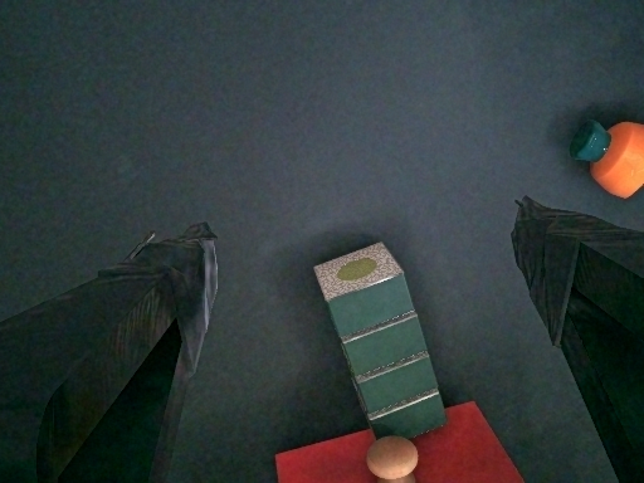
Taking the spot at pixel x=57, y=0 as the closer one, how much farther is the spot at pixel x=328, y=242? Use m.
about 0.063 m
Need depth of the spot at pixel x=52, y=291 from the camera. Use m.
about 0.330 m
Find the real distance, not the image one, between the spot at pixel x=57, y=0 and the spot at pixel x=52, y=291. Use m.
about 0.131 m
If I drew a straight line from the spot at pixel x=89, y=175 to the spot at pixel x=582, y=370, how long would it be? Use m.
about 0.246 m
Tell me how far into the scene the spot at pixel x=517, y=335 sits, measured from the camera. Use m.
about 0.389 m
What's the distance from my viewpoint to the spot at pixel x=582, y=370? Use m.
about 0.125 m
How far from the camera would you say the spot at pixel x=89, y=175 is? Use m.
about 0.313 m
